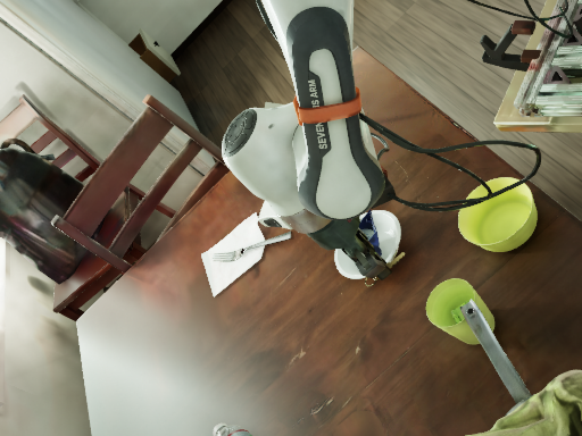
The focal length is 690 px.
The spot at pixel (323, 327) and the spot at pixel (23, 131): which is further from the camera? The spot at pixel (23, 131)
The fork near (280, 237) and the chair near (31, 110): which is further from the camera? The chair
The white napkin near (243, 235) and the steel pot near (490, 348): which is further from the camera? The white napkin
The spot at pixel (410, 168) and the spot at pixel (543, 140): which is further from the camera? The spot at pixel (543, 140)
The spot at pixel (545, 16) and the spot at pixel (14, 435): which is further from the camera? The spot at pixel (14, 435)
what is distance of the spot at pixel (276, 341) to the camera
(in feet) 4.2 feet
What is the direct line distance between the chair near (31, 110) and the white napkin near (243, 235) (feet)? 4.6 feet
